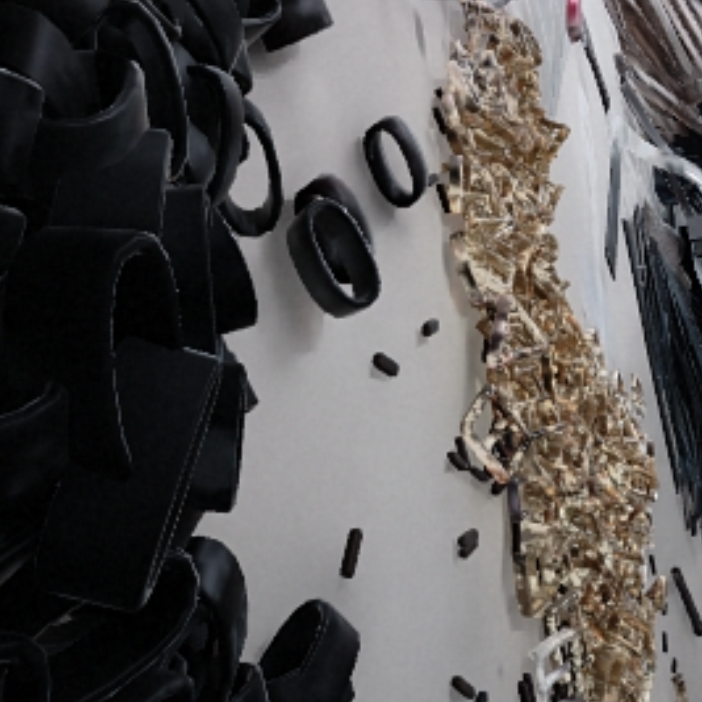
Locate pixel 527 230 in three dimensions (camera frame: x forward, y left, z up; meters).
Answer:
(0.265, -0.069, 0.048)

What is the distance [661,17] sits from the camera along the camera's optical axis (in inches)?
27.64

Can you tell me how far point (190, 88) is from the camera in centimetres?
9.7

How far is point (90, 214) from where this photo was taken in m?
0.06

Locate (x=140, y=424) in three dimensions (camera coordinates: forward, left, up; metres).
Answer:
(0.058, 0.017, -0.006)

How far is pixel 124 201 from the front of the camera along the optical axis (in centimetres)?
6.3

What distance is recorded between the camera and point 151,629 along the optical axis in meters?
0.07

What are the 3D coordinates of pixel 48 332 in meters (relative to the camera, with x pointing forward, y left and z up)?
(0.053, 0.022, 0.002)

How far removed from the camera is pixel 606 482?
27.3 centimetres

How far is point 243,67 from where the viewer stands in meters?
0.11

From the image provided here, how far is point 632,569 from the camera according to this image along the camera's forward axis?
284mm

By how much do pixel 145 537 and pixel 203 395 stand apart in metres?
0.01

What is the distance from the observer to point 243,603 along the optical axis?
95 mm
